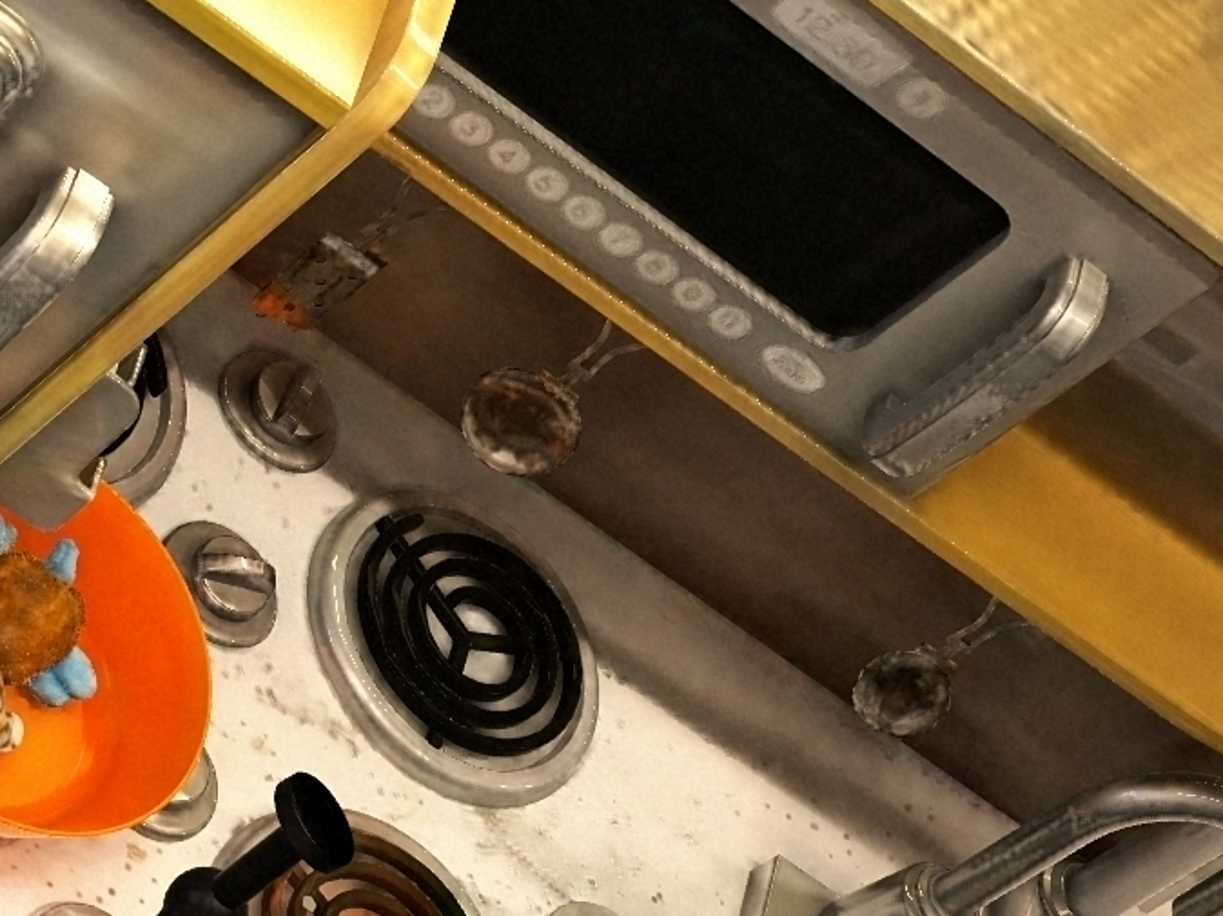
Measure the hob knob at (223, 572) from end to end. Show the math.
True size ≈ 3.3 cm
Edges: (197, 548), (262, 608)
Size in the image = √((262 - 197)² + (608 - 548)²) = 88 px
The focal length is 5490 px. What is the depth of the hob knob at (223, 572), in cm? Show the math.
Depth = focal length · true size / size in the image = 5490 · 3.3 / 88 = 205.9 cm
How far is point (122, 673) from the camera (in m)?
1.964
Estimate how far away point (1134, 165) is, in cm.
178.3
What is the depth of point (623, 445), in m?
2.163
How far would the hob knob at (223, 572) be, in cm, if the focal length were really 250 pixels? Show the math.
Depth = focal length · true size / size in the image = 250 · 3.3 / 88 = 9.4 cm
